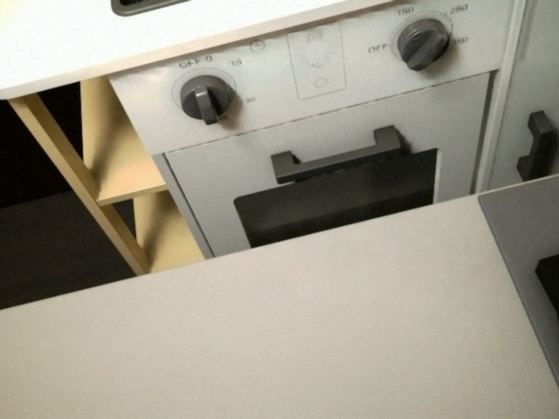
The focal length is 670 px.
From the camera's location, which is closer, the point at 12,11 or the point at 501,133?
the point at 12,11

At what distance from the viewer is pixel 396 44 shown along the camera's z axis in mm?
545

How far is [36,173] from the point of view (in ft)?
3.83

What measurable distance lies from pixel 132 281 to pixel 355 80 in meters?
0.25

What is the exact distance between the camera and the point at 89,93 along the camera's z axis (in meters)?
0.74

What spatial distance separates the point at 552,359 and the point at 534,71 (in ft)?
0.91

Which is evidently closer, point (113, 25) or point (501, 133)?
point (113, 25)

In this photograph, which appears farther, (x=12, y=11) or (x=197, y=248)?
(x=197, y=248)

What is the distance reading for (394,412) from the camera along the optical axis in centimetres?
45.0

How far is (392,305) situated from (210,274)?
0.463ft

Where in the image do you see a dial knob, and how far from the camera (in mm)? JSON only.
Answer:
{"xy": [430, 39], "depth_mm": 525}

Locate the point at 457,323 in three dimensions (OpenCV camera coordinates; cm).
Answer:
(12.5, 8.0, 47.5)

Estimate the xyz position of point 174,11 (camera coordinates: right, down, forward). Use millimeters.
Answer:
(-79, -149, 507)

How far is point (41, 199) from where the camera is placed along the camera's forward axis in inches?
44.97

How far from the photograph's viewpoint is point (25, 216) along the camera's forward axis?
1128 mm

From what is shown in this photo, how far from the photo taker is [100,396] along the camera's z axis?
486 mm

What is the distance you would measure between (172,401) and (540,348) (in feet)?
0.84

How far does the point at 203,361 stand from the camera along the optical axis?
19.22 inches
